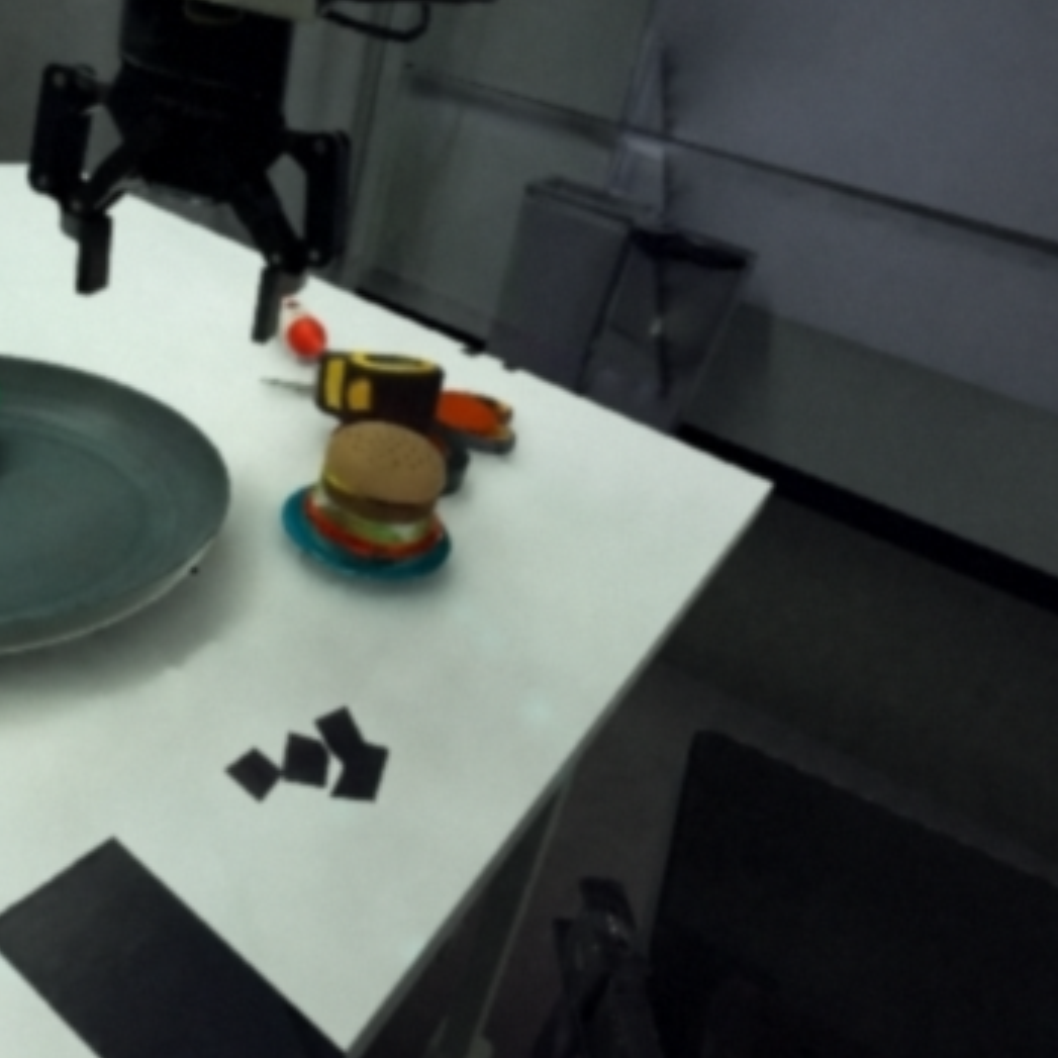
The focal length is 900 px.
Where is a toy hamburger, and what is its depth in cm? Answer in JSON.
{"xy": [368, 465], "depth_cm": 46.5}
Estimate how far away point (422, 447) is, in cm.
48.8
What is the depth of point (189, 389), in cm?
64.0
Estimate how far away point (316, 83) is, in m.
2.170
